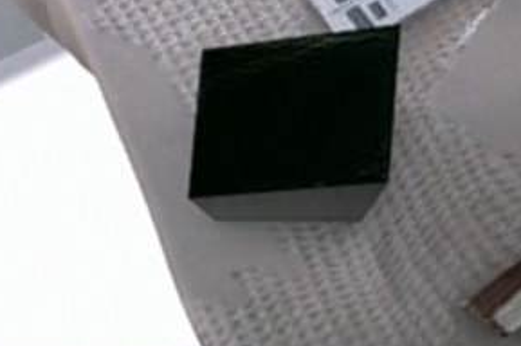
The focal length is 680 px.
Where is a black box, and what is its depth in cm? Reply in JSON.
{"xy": [267, 127], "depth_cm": 36.9}
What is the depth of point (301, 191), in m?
0.361
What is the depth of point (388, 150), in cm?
35.8
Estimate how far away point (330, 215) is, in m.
0.425
